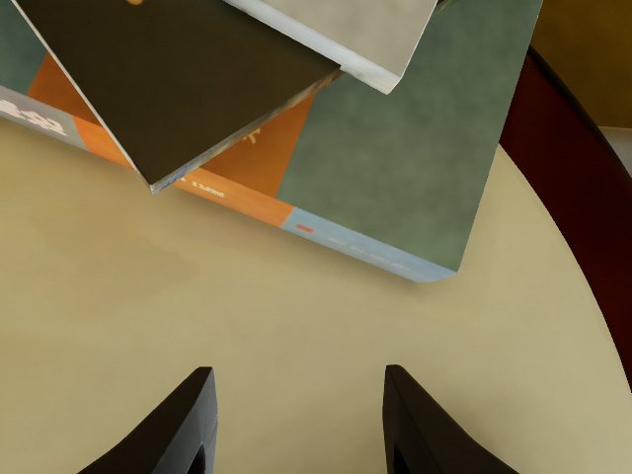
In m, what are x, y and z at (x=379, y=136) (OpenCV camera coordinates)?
(0.021, -0.033, 0.189)

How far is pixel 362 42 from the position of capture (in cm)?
12.8

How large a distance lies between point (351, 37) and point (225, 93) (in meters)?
0.03

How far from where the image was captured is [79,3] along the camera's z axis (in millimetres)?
124

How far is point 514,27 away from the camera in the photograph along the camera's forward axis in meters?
0.20

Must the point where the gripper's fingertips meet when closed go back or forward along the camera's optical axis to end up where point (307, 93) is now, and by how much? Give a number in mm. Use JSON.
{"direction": "forward", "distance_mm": 21}

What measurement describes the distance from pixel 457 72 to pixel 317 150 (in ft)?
0.19

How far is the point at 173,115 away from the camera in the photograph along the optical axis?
124 mm

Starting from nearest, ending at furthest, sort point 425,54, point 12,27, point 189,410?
point 189,410 → point 12,27 → point 425,54

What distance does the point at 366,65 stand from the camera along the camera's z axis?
0.13m

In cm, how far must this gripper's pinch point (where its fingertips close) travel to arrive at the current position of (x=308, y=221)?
8.1

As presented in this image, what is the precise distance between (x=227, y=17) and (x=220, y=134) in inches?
1.11

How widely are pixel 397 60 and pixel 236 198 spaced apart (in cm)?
8.2

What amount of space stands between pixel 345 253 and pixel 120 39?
0.12 meters

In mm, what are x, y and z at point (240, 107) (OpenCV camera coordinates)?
(-17, -29, 128)

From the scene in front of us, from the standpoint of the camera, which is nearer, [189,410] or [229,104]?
[189,410]

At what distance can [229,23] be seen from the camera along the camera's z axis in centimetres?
13.0

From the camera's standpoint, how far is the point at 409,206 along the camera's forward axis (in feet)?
0.62

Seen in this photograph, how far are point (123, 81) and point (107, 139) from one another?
0.06 metres

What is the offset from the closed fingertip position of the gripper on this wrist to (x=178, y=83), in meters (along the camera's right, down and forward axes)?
(-0.027, -0.065, 0.009)

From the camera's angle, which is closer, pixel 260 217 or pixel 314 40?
pixel 314 40

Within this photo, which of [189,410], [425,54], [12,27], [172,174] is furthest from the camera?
[425,54]

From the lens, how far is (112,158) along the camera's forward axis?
0.20 meters

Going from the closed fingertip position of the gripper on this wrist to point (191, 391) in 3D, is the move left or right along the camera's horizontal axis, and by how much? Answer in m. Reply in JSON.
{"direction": "left", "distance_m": 0.018}

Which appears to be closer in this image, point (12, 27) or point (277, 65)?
point (277, 65)

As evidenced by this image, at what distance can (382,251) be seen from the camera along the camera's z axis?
19.3cm

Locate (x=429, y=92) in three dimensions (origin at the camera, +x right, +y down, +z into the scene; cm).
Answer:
(3.8, -4.9, 19.5)
